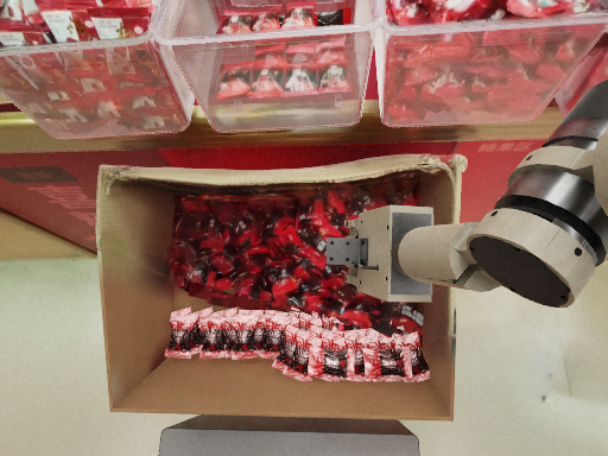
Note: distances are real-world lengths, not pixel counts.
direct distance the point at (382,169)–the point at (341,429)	58 cm
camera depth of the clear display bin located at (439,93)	38 cm
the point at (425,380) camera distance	53 cm
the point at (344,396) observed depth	50 cm
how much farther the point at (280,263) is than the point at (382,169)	16 cm
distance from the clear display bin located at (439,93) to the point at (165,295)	49 cm
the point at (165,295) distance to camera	62 cm
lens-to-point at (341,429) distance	78 cm
